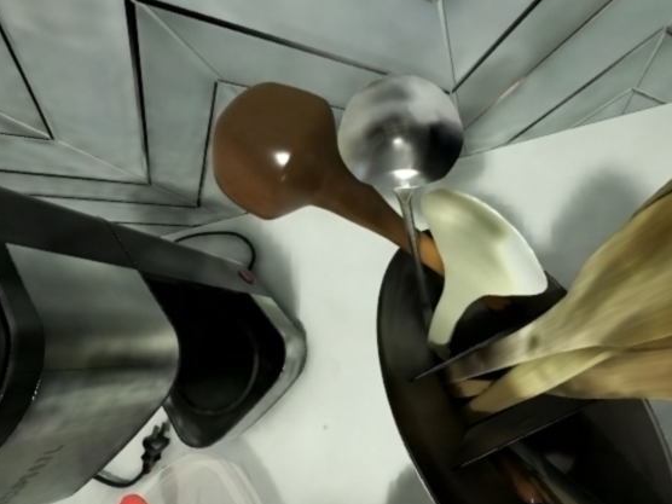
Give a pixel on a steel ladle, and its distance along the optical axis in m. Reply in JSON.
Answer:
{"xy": [399, 135], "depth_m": 0.186}

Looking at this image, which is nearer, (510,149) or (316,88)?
(316,88)

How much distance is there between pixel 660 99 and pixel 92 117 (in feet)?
1.55

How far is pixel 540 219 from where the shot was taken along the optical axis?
1.070ft

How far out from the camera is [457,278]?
23.8 centimetres

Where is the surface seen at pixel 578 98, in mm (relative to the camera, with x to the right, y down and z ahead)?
(211, -134, 292)

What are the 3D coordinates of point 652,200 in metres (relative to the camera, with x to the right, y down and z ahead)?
(0.105, -0.017, 0.108)

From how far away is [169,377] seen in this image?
0.23 meters

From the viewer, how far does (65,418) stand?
0.19 meters

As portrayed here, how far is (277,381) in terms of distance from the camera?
350 mm

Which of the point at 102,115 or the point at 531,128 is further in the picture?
the point at 531,128

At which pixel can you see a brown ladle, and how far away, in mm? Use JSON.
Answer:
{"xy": [266, 148], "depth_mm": 187}

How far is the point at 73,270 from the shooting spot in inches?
8.93

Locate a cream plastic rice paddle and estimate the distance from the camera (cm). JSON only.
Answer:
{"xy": [471, 253], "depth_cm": 22.3}

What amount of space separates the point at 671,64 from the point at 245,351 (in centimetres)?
44.3

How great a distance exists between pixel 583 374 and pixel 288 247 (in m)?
0.32

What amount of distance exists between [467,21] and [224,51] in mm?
152

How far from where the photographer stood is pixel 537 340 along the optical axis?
7.03 inches

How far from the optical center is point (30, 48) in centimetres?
23.1

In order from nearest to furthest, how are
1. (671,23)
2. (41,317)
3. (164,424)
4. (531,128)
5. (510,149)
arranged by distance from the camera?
(41,317) → (671,23) → (531,128) → (510,149) → (164,424)
